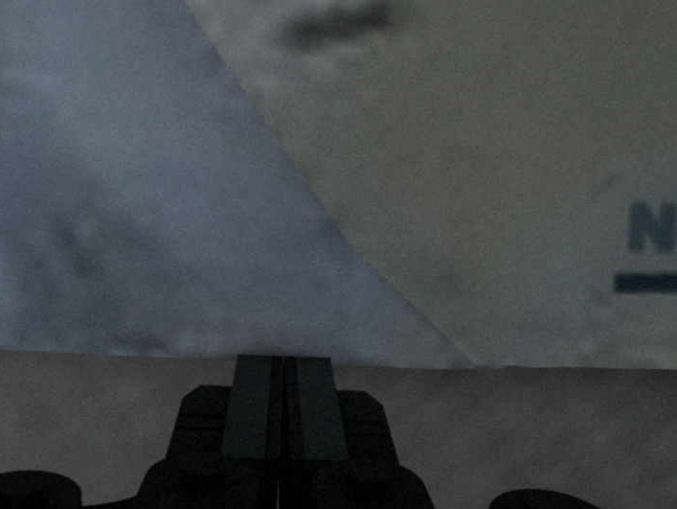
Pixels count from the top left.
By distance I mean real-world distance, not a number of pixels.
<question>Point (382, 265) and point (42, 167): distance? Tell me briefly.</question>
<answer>The distance separating point (382, 265) and point (42, 167) is roughly 5.0 centimeters.</answer>
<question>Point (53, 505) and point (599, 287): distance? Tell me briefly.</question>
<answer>The distance separating point (53, 505) and point (599, 287) is roughly 8.4 centimeters.</answer>
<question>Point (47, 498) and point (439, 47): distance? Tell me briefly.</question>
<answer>The distance separating point (47, 498) and point (439, 47) is roughly 7.9 centimeters.</answer>
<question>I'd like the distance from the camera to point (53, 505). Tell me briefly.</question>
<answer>The depth of point (53, 505) is 10.5 centimeters.</answer>
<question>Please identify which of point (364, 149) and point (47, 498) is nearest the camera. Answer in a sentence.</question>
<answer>Of point (364, 149) and point (47, 498), the one in front from the camera's view is point (47, 498).</answer>
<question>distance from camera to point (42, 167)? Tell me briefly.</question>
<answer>Along the camera's viewing axis, point (42, 167) is 14.7 centimeters out.</answer>
